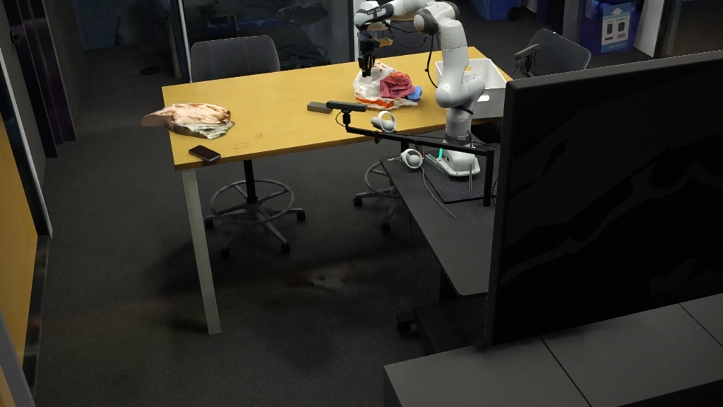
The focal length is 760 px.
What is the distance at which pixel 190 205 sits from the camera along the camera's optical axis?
3465 mm

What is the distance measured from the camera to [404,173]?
3424 millimetres

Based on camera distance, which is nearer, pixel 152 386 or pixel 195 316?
pixel 152 386

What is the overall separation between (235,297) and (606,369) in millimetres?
2147

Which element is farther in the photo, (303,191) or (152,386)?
(303,191)

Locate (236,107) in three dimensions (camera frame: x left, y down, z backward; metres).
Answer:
(0.636, -0.489, -3.836)

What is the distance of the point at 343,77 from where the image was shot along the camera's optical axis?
4.131 meters

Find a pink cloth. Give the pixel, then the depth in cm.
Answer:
(390, 83), 377.0 cm

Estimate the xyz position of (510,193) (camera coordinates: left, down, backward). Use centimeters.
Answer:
(-37.6, -2.6, -190.1)

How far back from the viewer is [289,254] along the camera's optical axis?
4463 millimetres

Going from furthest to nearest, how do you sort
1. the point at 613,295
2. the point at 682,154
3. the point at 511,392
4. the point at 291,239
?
the point at 291,239 → the point at 511,392 → the point at 613,295 → the point at 682,154

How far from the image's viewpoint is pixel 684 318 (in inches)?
112.66

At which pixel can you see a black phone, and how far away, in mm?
(201,150), 3416 mm

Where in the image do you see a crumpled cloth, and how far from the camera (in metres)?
(217,131), 3.577 metres

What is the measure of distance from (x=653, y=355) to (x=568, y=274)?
0.824 metres

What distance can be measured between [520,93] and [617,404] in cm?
128.1

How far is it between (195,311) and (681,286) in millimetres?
2536

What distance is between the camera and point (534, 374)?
2.629m

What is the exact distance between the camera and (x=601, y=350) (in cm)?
272.3

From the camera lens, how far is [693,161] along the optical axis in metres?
2.028
